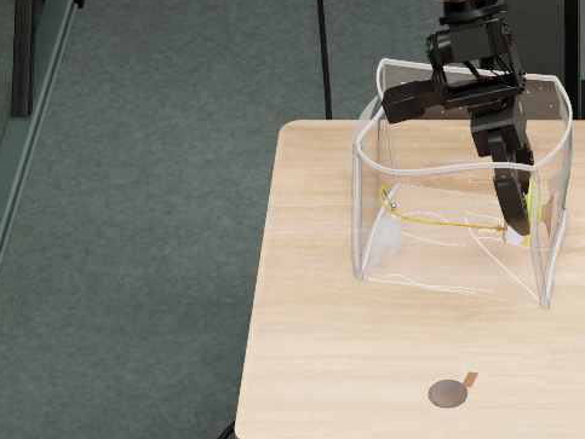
Tell me the distance from the viewpoint to pixel (x=269, y=38). [metres] Roughly is fine. Answer in JSON. Answer: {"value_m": 4.7}
Tell me the distance from the viewpoint to pixel (x=400, y=7). [metres] Roughly is fine. Answer in JSON. Answer: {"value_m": 4.8}
Tell me the distance from the viewpoint to pixel (x=345, y=420). [metres] Roughly is fine. Answer in JSON. Answer: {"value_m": 3.0}
